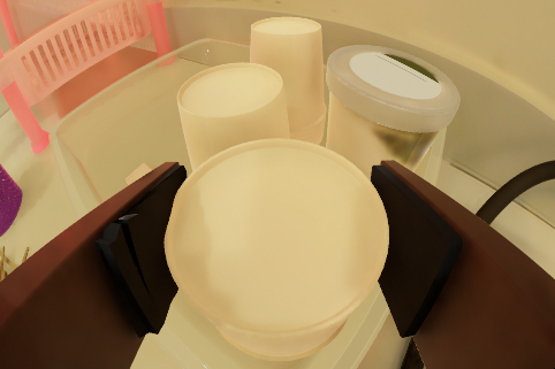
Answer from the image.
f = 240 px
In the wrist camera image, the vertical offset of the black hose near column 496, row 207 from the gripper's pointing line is 3.2 cm down.
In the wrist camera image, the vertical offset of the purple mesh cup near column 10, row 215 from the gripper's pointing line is 7.5 cm down.
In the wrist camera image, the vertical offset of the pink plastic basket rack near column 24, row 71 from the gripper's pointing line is 9.0 cm up.
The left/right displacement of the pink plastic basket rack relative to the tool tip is 33.9 cm left.
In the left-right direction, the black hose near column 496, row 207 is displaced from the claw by 14.6 cm right.
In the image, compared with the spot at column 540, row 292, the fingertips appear higher.
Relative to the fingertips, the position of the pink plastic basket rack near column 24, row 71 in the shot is higher.
